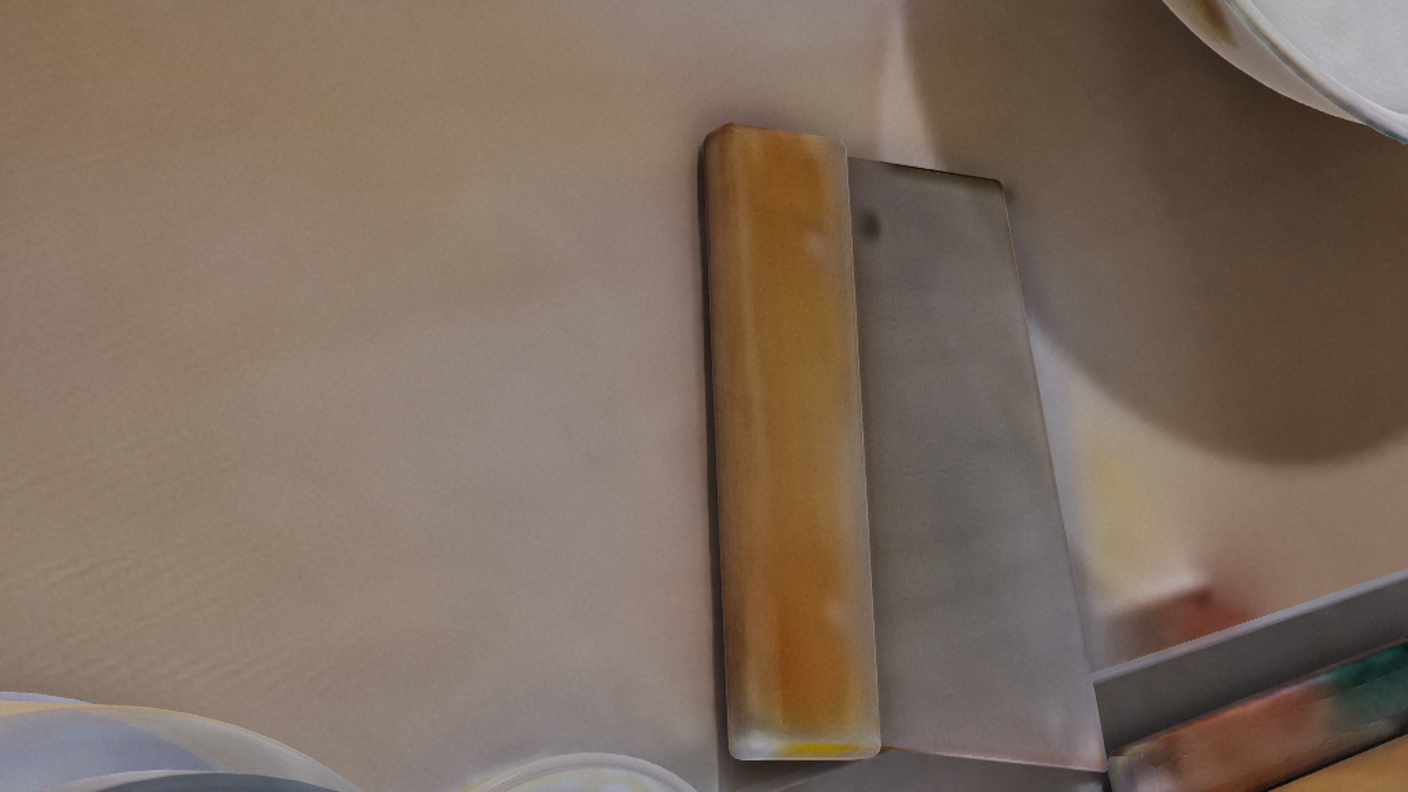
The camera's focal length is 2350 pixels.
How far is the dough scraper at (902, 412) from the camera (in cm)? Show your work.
Real span ≈ 14.5 cm
Endpoints: (892, 163), (918, 753)
Apparent span = √((918 - 892)² + (753 - 163)²) = 591 px
Depth = focal length · real span / apparent span = 2350 · 14.5 / 591 = 57.7 cm
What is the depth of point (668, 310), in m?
0.551
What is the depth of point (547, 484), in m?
0.525
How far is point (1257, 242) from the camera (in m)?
0.655
